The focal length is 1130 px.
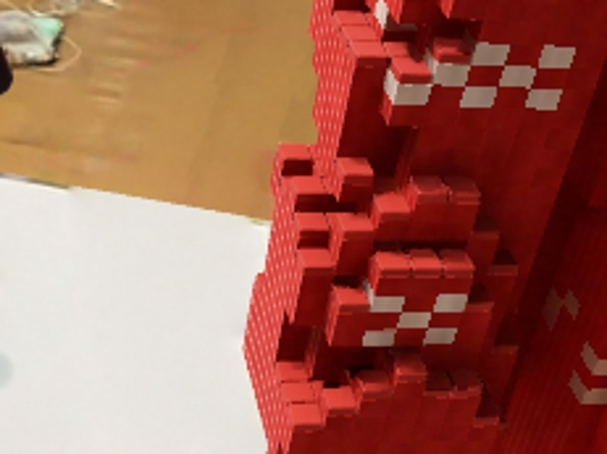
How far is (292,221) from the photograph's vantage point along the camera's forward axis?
24.8 centimetres

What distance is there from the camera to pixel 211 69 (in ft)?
4.78

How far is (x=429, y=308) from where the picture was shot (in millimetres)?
244

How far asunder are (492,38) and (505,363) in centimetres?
8.2

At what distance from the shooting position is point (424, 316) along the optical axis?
245 millimetres

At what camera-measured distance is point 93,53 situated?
144.7cm

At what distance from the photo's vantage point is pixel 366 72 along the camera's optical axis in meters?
0.23

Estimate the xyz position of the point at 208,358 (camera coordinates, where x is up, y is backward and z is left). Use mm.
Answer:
(-60, -513, 43)

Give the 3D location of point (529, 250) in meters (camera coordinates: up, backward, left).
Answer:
(-0.006, -0.259, -0.051)

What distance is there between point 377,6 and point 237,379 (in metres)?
0.29

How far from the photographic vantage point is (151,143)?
1.28 metres

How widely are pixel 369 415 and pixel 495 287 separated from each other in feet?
0.13

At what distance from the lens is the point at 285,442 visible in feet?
0.83

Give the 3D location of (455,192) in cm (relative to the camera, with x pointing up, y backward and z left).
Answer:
(0.7, -23.7, -3.1)

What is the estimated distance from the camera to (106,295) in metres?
0.54
